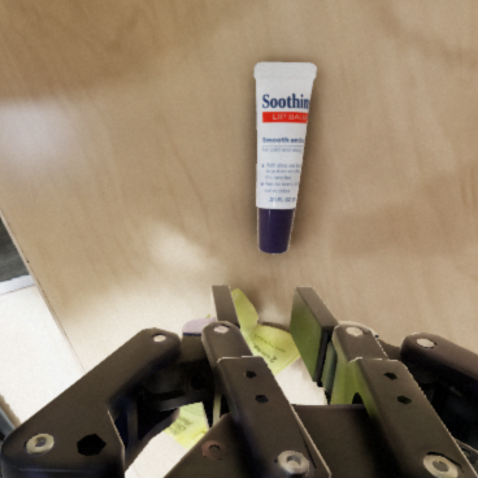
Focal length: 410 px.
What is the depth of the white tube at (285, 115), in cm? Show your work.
Real span: about 6.3 cm
Edge pixels: (285, 62), (285, 208)
Span in pixels = 208 - 62 = 146 px
Depth = focal length * real span / span in pixels = 410 * 6.3 / 146 = 17.7 cm
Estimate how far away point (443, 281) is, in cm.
22.3
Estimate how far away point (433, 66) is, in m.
0.186
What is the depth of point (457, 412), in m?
0.118
